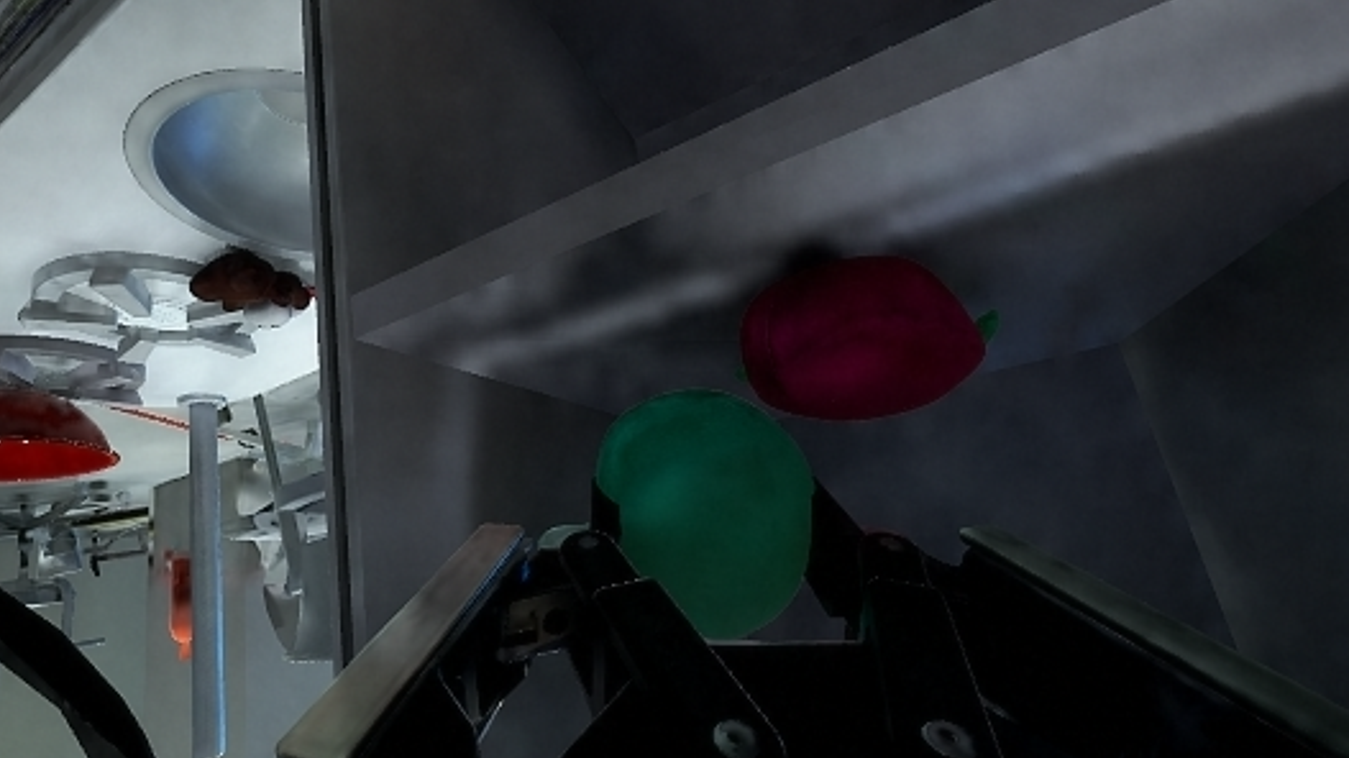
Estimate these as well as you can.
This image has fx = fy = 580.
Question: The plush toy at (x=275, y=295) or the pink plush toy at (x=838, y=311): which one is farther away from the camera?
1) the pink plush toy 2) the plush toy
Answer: 2

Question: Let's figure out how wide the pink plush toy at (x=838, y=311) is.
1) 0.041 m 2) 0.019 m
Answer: 1

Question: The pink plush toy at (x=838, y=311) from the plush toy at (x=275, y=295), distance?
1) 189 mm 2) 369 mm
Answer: 2

